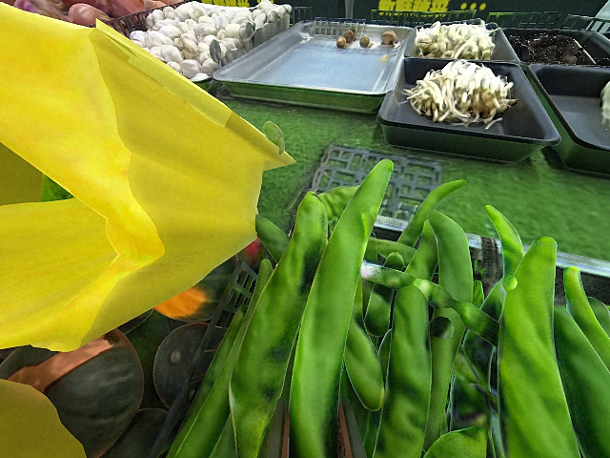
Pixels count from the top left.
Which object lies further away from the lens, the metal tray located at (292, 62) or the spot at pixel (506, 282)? The metal tray located at (292, 62).
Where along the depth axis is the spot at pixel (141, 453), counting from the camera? 0.223 m.
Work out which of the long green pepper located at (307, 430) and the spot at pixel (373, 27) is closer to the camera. The long green pepper located at (307, 430).
